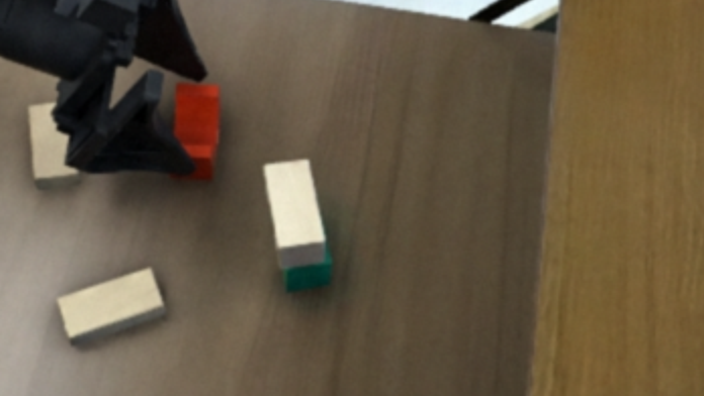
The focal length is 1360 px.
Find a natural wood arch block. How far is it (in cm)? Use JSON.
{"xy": [292, 215], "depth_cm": 84.9}
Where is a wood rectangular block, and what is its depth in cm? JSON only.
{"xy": [88, 316], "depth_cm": 84.2}
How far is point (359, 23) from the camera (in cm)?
102.1
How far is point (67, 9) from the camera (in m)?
0.81
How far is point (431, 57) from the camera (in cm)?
100.8
